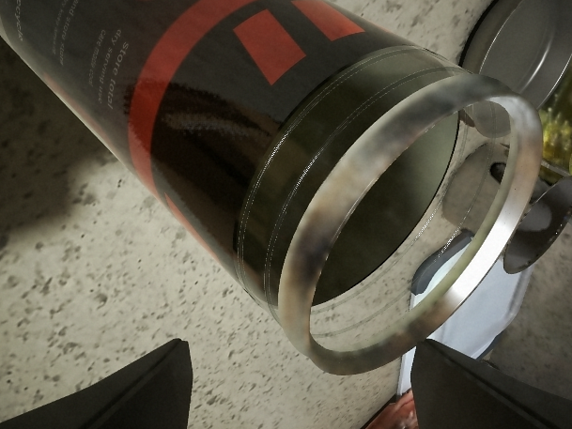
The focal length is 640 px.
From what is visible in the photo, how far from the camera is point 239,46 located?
0.14 m

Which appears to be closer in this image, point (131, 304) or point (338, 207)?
point (338, 207)

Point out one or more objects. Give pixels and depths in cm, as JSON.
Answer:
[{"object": "tennis ball can", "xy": [413, 160], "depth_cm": 18.8}]

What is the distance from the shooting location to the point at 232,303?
480mm

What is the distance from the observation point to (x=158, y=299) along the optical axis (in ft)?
1.40

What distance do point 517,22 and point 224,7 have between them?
1.370ft

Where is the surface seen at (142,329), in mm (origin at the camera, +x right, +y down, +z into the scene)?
(-96, 77, 432)

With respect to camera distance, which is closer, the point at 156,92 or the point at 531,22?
the point at 156,92

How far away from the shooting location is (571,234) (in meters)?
0.73

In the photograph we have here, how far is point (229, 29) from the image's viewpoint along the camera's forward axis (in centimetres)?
14.8

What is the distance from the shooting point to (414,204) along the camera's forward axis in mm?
187

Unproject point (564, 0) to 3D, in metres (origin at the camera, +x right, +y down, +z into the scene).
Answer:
(0.224, -0.172, 0.518)

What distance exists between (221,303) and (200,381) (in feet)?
0.26

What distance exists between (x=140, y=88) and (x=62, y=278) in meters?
0.23

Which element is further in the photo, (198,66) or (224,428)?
(224,428)

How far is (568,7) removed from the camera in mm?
523

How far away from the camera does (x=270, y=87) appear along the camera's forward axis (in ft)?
0.44

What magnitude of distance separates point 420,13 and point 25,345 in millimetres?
329
